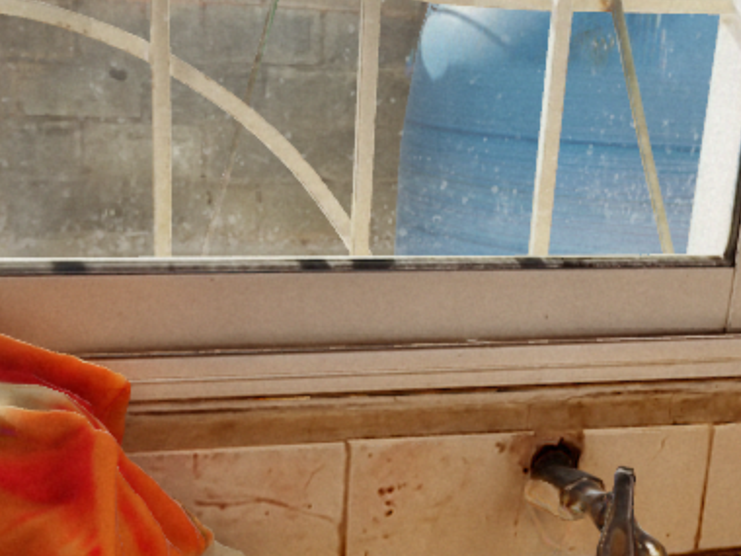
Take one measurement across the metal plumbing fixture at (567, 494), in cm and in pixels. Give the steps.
True size ~ 3.3 cm
Edges: (560, 518), (576, 470)
Size in the image = sqrt((576 - 560)**2 + (518 - 470)**2) = 51 px
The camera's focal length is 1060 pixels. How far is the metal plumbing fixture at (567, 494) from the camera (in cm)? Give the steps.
Depth = focal length * true size / size in the image = 1060 * 3.3 / 51 = 68.6 cm
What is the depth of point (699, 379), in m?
0.75
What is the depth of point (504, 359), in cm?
70.2
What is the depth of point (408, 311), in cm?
70.5
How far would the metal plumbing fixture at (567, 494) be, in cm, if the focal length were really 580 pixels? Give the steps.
Depth = focal length * true size / size in the image = 580 * 3.3 / 51 = 37.5 cm
